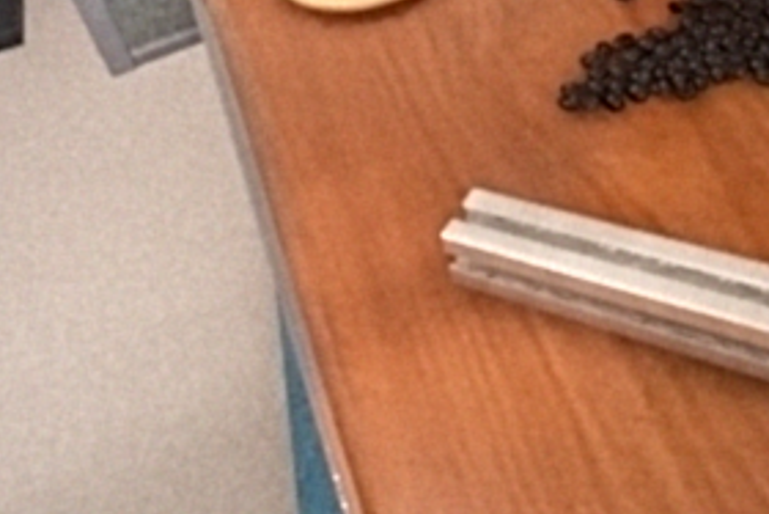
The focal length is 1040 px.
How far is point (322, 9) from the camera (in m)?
0.418
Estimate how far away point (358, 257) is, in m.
0.326
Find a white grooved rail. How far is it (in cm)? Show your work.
Pixel: (564, 276)
Edge pixels: (681, 353), (710, 250)
Size in pixels = sqrt((710 - 681)^2 + (353 - 250)^2) = 107 px
Real size ≈ 2.9 cm
Distance = focal length * real size / size in pixels = 1040 * 2.9 / 107 = 28.2 cm
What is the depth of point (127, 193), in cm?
149.3
